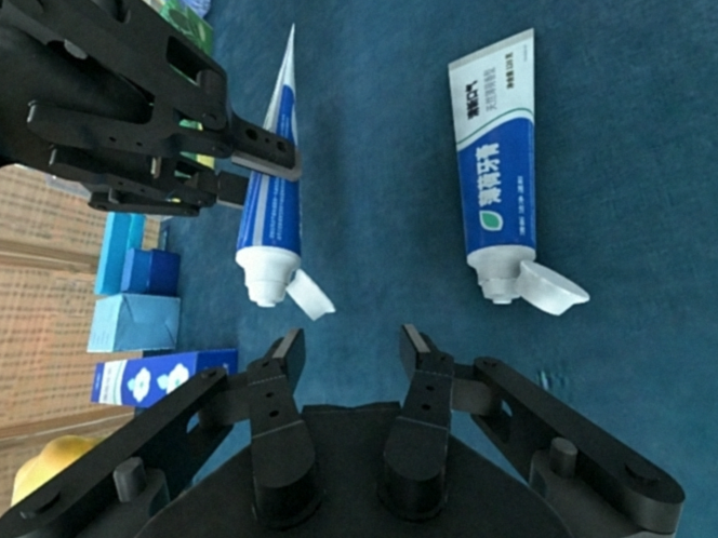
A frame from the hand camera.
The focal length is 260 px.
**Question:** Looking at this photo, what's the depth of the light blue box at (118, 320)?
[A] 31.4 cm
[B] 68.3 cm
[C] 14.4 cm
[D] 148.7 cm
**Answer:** [A]

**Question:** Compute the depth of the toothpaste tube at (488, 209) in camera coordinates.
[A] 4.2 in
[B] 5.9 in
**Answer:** [B]

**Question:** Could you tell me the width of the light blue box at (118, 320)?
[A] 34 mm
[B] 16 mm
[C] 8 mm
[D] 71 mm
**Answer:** [D]

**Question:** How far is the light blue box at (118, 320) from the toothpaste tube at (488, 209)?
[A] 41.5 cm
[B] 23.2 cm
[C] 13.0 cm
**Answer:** [A]

